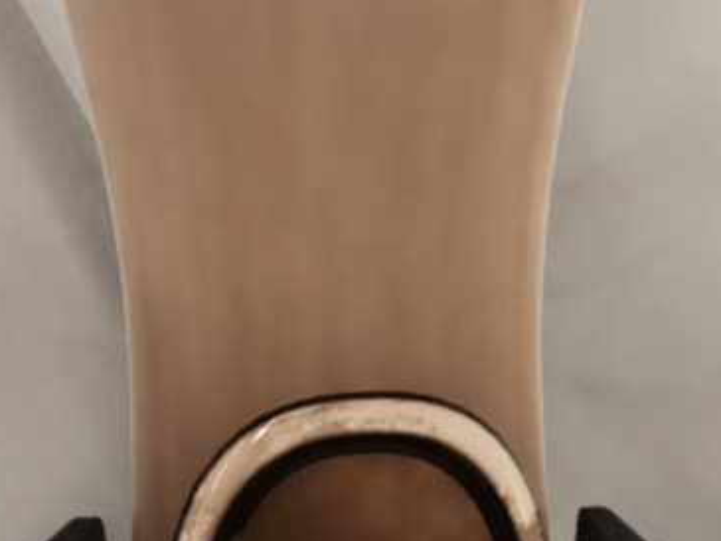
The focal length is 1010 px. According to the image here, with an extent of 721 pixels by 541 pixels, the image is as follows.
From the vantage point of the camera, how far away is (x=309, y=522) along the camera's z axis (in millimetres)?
90

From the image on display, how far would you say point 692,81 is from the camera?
0.245 metres

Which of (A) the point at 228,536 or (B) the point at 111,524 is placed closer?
(A) the point at 228,536

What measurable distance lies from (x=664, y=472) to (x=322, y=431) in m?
0.122

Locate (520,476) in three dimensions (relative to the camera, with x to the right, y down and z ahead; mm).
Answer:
(15, 19, 96)

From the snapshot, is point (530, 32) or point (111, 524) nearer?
point (530, 32)

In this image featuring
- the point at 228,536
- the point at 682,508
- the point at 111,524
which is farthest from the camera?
the point at 682,508

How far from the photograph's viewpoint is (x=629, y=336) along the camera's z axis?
223 millimetres

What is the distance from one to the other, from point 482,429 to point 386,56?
0.035 metres

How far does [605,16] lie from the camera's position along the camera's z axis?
0.246 meters

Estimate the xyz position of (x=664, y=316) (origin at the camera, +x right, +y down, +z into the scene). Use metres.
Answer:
(0.067, 0.010, 0.223)

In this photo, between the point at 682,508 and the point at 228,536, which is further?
the point at 682,508

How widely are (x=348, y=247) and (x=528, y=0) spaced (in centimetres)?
3.0

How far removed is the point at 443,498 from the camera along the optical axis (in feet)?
0.303

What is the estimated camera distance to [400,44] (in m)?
0.090

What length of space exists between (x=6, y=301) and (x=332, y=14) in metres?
0.070

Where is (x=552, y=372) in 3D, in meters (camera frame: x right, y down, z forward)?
(0.041, 0.022, 0.220)

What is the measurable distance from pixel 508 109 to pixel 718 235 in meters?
0.152

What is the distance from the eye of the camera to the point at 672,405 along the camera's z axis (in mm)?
205

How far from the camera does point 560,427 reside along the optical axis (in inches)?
8.15

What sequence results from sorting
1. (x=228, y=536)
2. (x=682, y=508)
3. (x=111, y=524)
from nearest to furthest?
(x=228, y=536), (x=111, y=524), (x=682, y=508)

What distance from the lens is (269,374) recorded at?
9.1cm

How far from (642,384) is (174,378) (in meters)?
0.141
